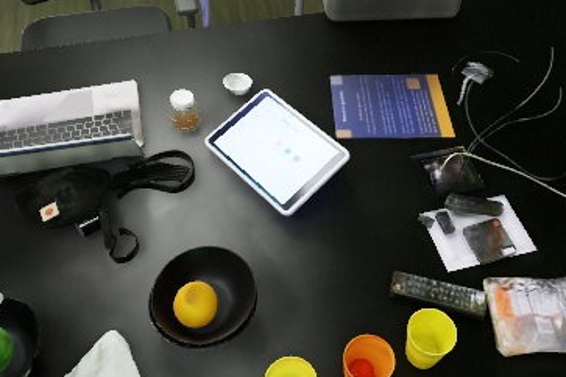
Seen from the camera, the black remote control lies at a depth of 1.06 meters.
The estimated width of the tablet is 0.18 meters.
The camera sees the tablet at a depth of 1.21 meters.
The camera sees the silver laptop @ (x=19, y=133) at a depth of 1.29 meters.
